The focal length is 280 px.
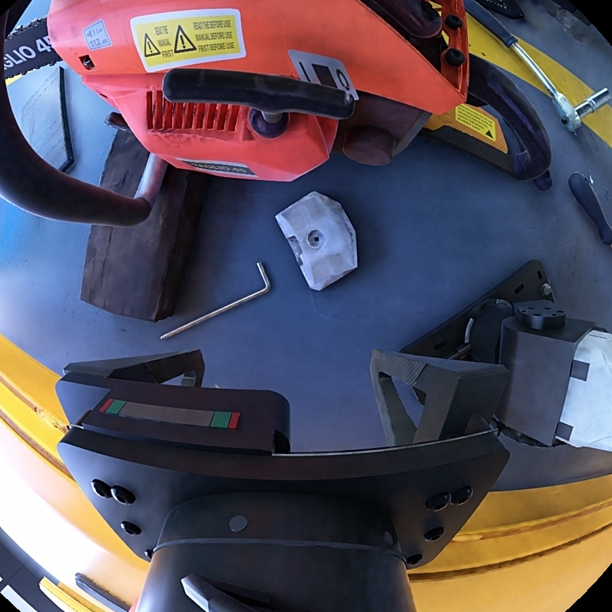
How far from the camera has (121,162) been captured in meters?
0.224

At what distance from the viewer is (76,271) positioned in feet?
0.953

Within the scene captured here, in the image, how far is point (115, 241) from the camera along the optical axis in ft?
0.778

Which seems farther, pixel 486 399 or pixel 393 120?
pixel 393 120

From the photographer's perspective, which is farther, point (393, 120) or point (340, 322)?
point (340, 322)

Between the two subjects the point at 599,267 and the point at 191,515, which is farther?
the point at 599,267

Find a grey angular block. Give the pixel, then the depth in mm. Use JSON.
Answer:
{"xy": [315, 222], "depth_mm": 243}

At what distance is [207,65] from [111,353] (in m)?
0.341

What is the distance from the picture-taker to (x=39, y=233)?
287 mm

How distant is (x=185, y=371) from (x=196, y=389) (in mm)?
61

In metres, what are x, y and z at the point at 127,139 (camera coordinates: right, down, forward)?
(-0.186, -0.177, 0.220)

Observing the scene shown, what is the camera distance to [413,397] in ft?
0.930

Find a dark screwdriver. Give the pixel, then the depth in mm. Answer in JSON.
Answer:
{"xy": [588, 196], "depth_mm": 205}

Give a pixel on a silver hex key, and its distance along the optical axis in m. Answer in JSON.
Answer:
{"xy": [211, 315], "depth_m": 0.280}

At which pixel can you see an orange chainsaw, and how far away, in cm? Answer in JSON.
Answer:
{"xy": [193, 130], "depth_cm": 12.9}

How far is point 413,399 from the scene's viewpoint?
284 millimetres

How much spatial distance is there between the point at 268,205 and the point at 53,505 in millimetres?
347

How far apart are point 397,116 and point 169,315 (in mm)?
274

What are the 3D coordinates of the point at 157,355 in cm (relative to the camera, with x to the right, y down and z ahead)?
(-6.1, 2.0, 10.4)

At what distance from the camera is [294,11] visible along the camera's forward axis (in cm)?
6.9

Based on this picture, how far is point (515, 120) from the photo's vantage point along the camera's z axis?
0.140 metres
